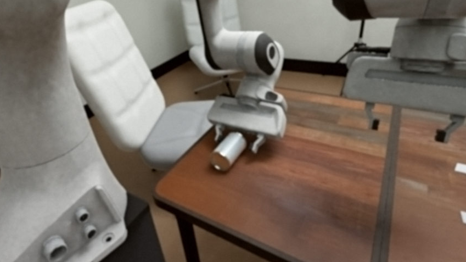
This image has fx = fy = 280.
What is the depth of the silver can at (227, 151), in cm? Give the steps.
Real span ≈ 10.2 cm
Opposite edges: (214, 166), (242, 136)
Apparent span = √((242 - 214)² + (166 - 136)²) = 41 px
Depth = focal length × real span / apparent span = 280 × 10.2 / 41 = 69.7 cm
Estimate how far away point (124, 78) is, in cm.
141.8
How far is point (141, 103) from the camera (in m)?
1.499
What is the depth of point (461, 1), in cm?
30.9
